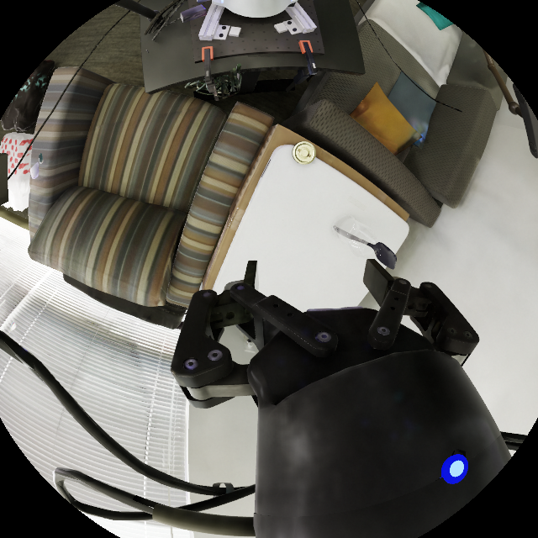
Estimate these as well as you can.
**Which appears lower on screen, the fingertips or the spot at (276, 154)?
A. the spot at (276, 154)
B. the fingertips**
B.

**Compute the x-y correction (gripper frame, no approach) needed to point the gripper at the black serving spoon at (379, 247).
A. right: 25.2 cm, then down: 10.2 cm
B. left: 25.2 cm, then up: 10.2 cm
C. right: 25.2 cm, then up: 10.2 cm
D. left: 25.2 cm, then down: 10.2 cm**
A.

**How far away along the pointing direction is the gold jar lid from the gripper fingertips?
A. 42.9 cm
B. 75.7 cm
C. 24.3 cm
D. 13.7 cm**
A.

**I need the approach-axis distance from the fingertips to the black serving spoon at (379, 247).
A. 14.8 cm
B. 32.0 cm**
B.

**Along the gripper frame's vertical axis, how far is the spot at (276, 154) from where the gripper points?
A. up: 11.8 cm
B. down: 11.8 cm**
A.

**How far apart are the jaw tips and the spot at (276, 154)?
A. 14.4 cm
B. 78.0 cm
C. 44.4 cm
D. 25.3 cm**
C.

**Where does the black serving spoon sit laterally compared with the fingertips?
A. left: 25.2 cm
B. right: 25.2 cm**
B.

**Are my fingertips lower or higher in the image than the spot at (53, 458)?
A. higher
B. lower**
A.

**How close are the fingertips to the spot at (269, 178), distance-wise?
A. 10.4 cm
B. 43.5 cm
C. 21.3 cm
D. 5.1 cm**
B.

